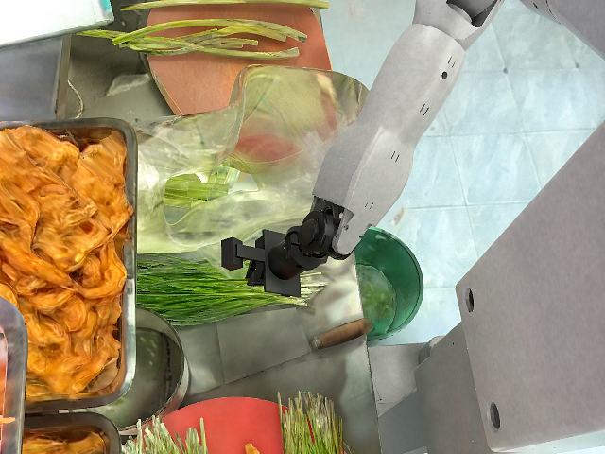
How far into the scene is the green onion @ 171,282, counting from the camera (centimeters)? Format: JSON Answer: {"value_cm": 99.6}
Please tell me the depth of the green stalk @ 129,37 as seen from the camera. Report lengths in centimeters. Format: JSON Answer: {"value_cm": 123.6}
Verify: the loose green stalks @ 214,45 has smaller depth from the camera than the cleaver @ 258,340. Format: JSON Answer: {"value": false}
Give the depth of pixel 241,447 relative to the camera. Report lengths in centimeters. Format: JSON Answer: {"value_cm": 88.9}
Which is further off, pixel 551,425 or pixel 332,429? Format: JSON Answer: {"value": "pixel 332,429"}
